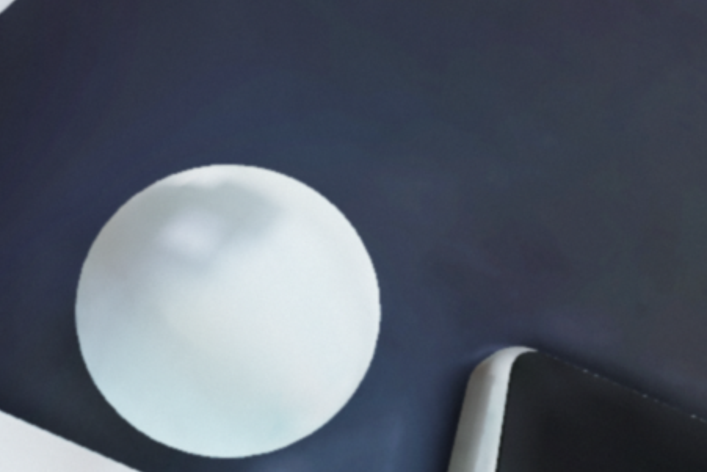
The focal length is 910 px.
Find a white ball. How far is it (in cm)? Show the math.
Position in the image: (267, 290)
Edges: (75, 311), (379, 311)
Size in pixels = 379 - 75 = 304 px
True size: about 5.6 cm
Depth = focal length * true size / size in pixels = 910 * 5.6 / 304 = 16.8 cm
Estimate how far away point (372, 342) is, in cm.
17.6
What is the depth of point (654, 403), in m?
0.243
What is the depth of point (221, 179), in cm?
16.7
